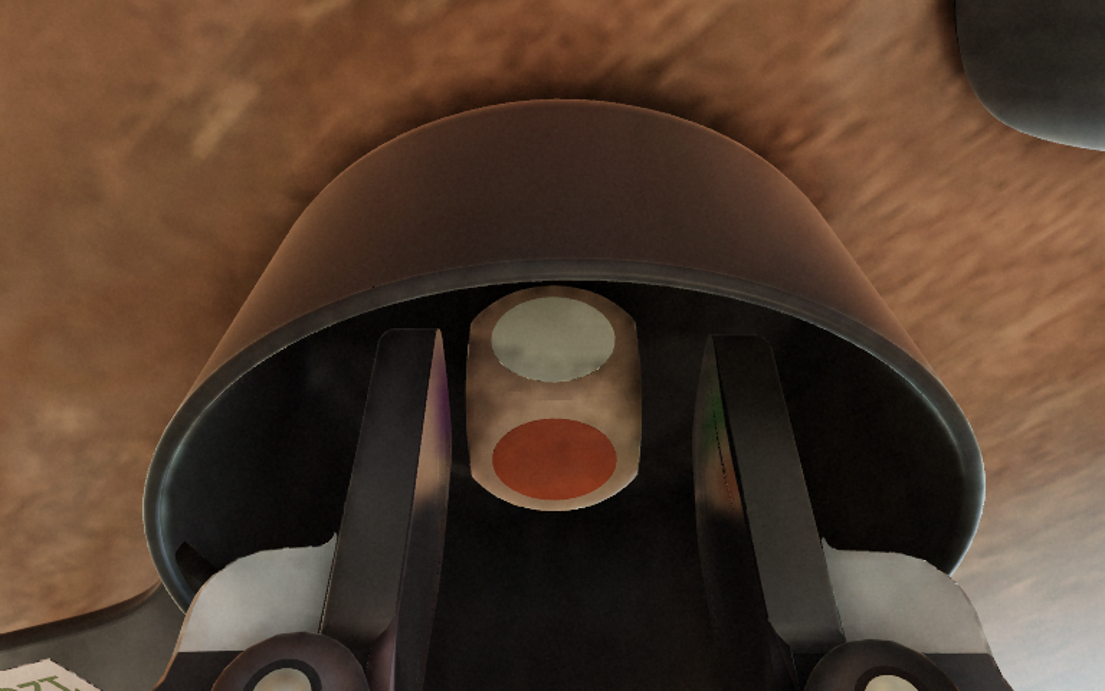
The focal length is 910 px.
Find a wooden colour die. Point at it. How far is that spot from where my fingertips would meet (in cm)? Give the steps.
Where the fingertips would meet: pixel (574, 390), depth ≈ 10.8 cm
Wooden colour die: pixel (570, 415), depth ≈ 10.4 cm
Ahead = object depth − fingertip depth = 10.4 − 10.8 = -0.4 cm
Right of the fingertips ≈ -0.1 cm
Down from the fingertips ≈ 0.3 cm
Distance = √(ahead² + right² + down²) = √((-0.4)² + (-0.1)² + 0.3²) = 0.5 cm
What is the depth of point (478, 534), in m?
0.141
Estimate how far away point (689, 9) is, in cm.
9.7
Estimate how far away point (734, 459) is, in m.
0.086
